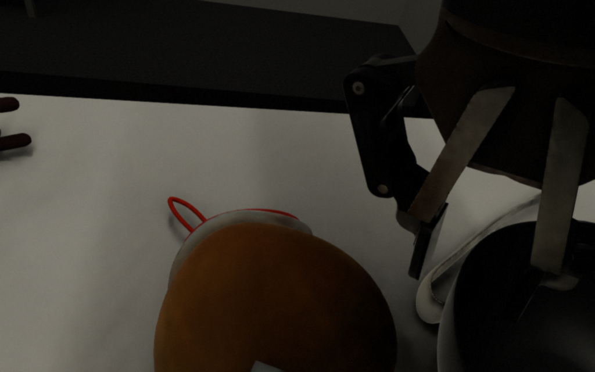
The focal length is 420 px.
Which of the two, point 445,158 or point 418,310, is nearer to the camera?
point 445,158

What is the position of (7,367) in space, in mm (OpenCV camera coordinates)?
(-140, 88, 206)

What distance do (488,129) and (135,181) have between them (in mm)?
245

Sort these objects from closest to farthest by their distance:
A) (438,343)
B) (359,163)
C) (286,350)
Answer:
1. (286,350)
2. (438,343)
3. (359,163)

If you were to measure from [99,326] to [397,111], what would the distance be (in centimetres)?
19.0

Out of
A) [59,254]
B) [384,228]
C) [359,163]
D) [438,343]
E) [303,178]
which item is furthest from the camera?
[359,163]

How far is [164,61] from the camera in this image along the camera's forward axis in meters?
1.844

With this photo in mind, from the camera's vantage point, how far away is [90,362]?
0.214 meters

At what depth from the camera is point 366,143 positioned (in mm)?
184

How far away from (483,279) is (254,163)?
0.187m

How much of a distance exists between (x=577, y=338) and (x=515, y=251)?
0.070m

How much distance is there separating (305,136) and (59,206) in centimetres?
20.0

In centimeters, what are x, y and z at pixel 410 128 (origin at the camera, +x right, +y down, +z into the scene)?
(11.1, -5.7, 41.8)

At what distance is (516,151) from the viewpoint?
153 millimetres

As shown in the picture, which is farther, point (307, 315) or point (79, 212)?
point (79, 212)

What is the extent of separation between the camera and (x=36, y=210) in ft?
0.899

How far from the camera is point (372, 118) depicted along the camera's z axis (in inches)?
6.95

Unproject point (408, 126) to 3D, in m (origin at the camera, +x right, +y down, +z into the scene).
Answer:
(0.110, -0.059, 0.420)

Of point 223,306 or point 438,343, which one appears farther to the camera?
point 438,343

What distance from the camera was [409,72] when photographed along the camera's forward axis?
167 millimetres

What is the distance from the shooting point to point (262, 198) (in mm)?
316

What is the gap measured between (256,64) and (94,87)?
70.3 centimetres

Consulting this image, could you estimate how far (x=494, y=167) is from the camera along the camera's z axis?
16.0 cm
